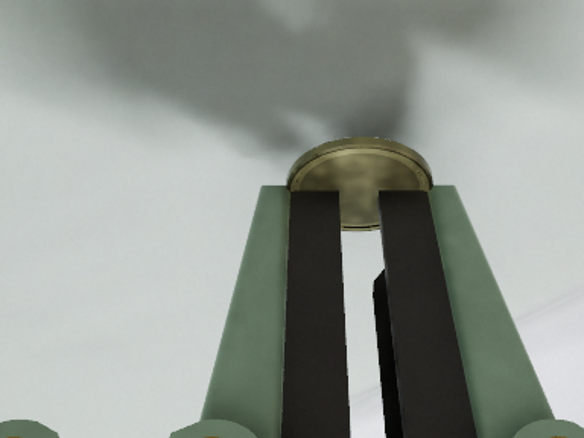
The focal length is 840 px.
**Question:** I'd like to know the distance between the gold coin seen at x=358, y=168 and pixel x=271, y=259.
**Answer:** Taking depth into account, the gold coin seen at x=358, y=168 and pixel x=271, y=259 are 0.021 m apart.

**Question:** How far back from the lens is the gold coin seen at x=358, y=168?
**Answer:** In camera coordinates, the gold coin seen at x=358, y=168 has a depth of 0.124 m.

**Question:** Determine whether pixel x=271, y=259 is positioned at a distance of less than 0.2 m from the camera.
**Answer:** Yes

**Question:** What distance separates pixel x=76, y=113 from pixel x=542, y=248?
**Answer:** Measured point to point, pixel x=76, y=113 and pixel x=542, y=248 are 0.109 m apart.

